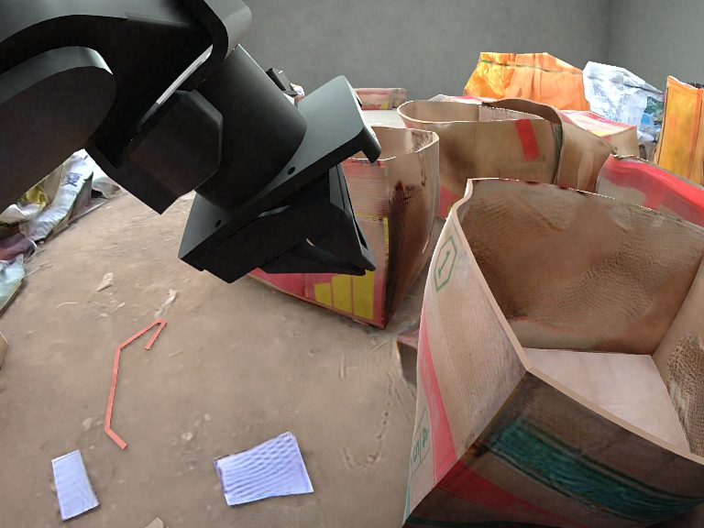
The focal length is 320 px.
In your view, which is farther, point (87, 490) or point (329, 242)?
point (87, 490)

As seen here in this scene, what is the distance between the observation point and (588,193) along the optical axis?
0.342m

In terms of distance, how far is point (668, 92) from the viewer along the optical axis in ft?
2.529

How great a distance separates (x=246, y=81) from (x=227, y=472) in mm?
380

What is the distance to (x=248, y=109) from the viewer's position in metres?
0.098

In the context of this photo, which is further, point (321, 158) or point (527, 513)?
point (527, 513)

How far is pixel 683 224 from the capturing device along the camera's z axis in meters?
0.285

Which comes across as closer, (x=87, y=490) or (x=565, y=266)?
(x=87, y=490)

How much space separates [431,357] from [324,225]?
5.10 inches

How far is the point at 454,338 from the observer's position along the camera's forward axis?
0.571 feet

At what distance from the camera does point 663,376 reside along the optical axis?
336 millimetres

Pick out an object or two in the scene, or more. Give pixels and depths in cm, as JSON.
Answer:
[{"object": "pale blue paper slip", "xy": [70, 478], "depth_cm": 23.6}, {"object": "red string", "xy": [119, 347], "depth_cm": 45.2}]

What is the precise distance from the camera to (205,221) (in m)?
0.134

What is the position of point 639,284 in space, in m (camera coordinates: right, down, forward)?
(0.446, 0.032, 0.356)

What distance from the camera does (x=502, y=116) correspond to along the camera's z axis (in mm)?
802

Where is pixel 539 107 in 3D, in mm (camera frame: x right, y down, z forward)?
(532, -444, 727)

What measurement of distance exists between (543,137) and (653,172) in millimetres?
260

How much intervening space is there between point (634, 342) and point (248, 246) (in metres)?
0.609
